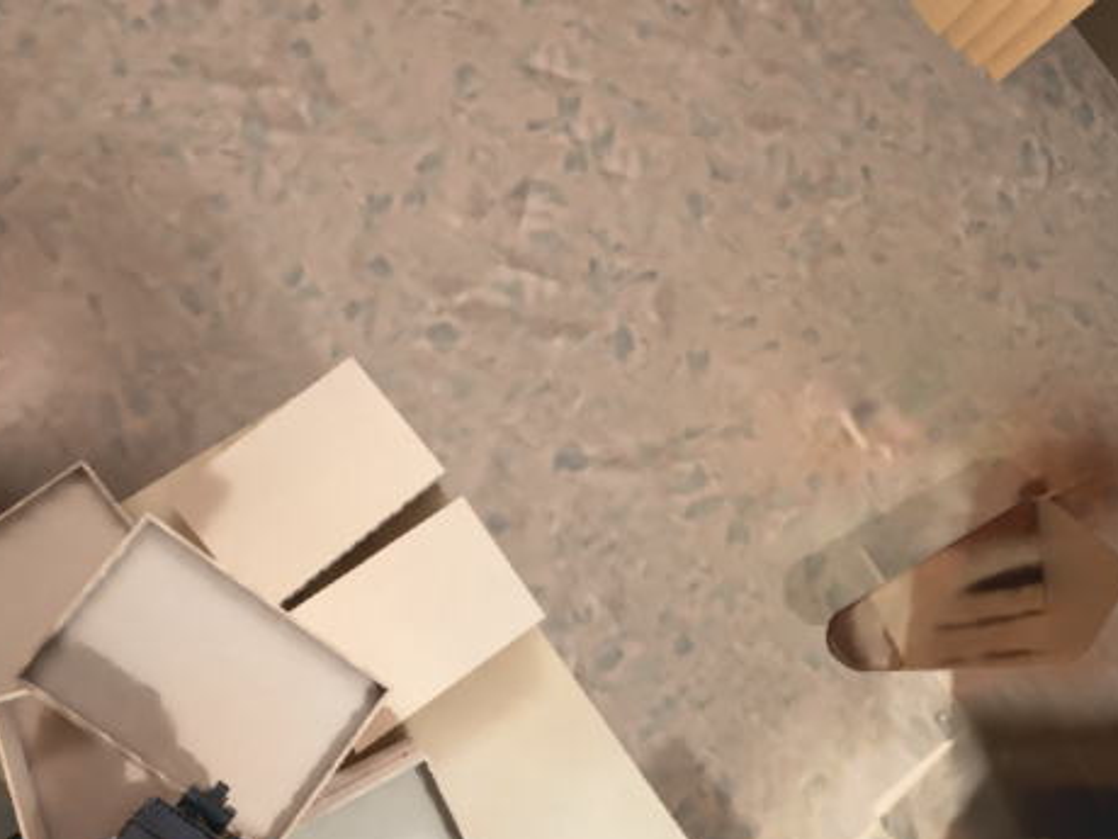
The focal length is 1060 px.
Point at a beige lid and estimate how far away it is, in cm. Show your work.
Location: (154, 645)
Edges: (77, 594), (330, 775)
Size in pixels = √((330 - 77)² + (775 - 594)²) = 311 px
True size ≈ 35.8 cm
Distance = focal length × true size / size in pixels = 1060 × 35.8 / 311 = 122.0 cm
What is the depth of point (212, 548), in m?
1.585
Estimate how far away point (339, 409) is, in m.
1.653
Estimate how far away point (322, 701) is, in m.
1.252
